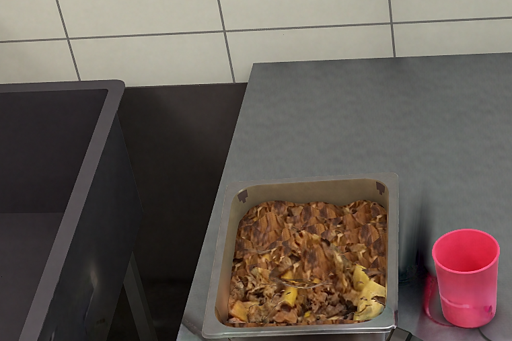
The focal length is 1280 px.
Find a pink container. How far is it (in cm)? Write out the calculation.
Location: (454, 251)
Opposite edges: (465, 228), (465, 328)
Size in pixels = 328 - 228 = 100 px
Real size ≈ 13.7 cm
Depth = focal length * real size / size in pixels = 1280 * 13.7 / 100 = 175.4 cm
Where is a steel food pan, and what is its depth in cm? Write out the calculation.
Location: (334, 192)
Opposite edges: (211, 270), (398, 270)
Size in pixels = 398 - 211 = 187 px
Real size ≈ 25.7 cm
Depth = focal length * real size / size in pixels = 1280 * 25.7 / 187 = 175.9 cm
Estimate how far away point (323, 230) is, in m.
1.857
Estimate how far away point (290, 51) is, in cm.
231.5
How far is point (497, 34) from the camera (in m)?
2.213
